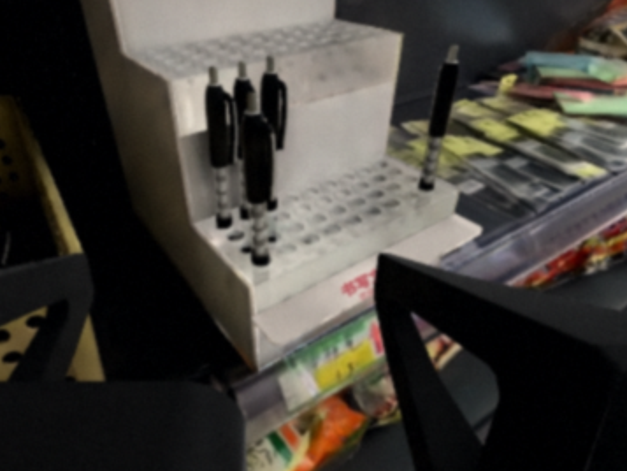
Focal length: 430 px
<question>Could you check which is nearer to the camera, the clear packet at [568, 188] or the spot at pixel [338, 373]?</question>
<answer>That's the spot at pixel [338, 373].</answer>
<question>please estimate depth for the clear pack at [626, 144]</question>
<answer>Maybe 564 millimeters.</answer>
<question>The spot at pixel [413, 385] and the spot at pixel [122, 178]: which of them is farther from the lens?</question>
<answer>The farther one is the spot at pixel [122, 178].</answer>
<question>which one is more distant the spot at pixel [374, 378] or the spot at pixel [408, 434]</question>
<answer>The spot at pixel [374, 378], it's more distant.</answer>
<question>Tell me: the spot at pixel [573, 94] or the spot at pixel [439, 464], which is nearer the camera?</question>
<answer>Closer: the spot at pixel [439, 464]</answer>
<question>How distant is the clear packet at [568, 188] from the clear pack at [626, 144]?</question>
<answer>Just about 158 millimeters.</answer>
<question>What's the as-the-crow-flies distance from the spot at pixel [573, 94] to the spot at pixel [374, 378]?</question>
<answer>Looks like 506 millimeters.</answer>
